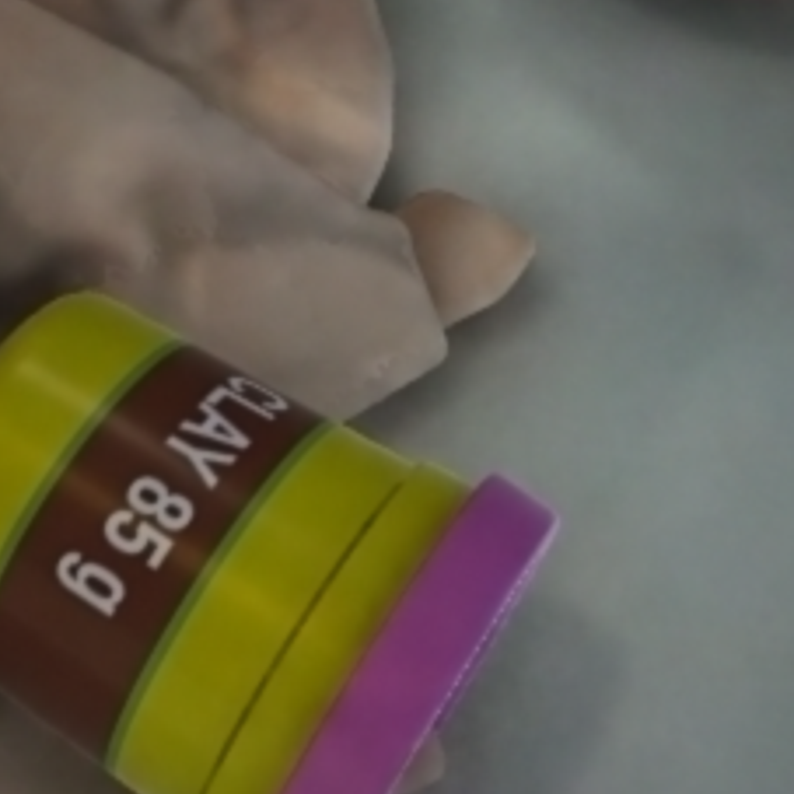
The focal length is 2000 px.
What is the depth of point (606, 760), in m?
0.233
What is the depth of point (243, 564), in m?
0.185
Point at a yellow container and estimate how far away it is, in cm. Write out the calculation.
Pixel: (260, 561)
Opposite edges: (42, 720), (254, 378)
Size in pixels = √((254 - 42)² + (720 - 378)²) = 402 px
True size ≈ 3.9 cm
Distance from the camera = focal length · true size / size in pixels = 2000 · 3.9 / 402 = 19.4 cm
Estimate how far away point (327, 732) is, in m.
0.178
